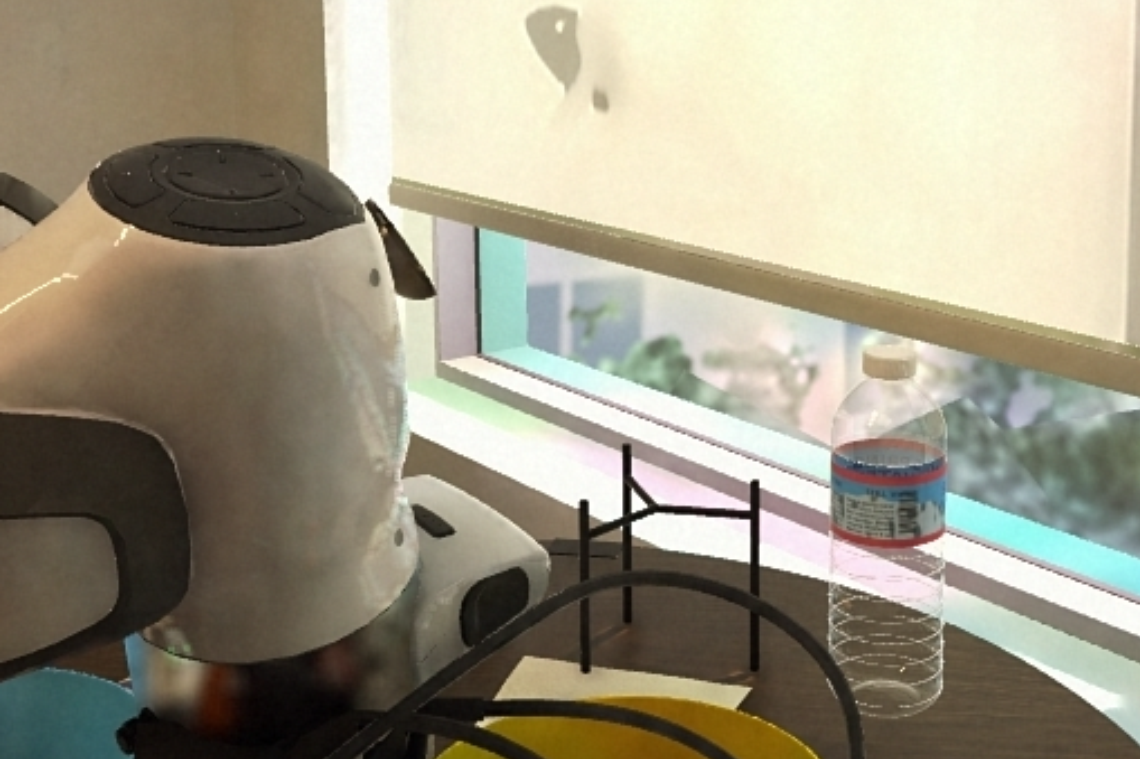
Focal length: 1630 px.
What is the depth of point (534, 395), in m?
2.093
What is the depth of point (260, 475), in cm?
42.8
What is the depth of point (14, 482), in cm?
39.3
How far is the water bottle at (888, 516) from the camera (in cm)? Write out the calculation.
Physical span: about 17.9 cm
Endpoints: (888, 380), (888, 715)
Span in the image = 715 - 380 = 335 px
Distance = focal length * physical span / span in the image = 1630 * 17.9 / 335 = 87.1 cm
